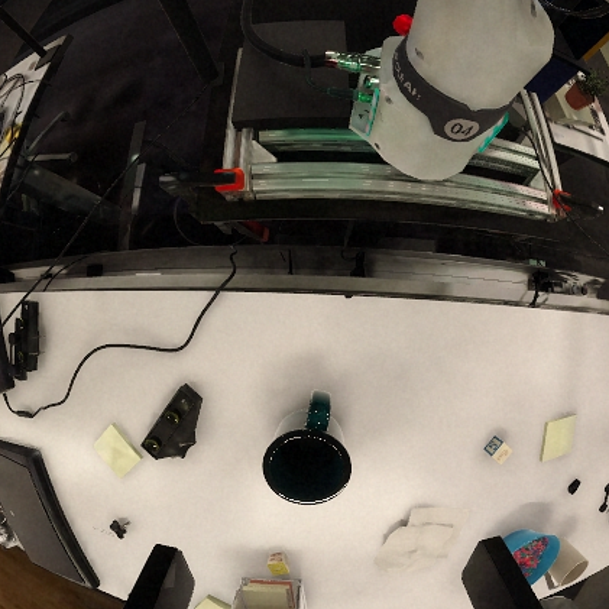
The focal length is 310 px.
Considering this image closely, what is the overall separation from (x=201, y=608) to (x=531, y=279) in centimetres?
119.6

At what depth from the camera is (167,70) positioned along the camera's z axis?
1249 millimetres

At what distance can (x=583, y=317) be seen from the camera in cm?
38.9

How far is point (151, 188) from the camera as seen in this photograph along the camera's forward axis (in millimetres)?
1234

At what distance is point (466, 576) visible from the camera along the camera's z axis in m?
0.058

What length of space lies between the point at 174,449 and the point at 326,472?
22.5cm

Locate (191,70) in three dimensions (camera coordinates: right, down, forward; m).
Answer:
(-0.594, -1.240, 1.241)

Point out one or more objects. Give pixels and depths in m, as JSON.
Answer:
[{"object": "black laptop", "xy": [29, 475], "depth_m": 0.404}, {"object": "white paper napkin", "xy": [446, 517], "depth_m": 0.395}, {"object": "dark green mug", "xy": [298, 462], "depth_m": 0.395}]

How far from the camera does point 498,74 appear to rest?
5.91 inches

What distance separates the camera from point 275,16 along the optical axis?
0.411 metres

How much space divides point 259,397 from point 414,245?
2.806 feet

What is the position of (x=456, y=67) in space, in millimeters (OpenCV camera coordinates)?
(109, -178, 164)

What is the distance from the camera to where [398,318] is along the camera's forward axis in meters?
0.407

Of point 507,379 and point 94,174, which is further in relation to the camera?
point 94,174

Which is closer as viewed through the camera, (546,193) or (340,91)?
(340,91)

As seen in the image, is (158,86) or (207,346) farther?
(158,86)

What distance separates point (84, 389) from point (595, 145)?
3.715 ft

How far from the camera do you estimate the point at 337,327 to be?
1.349 feet
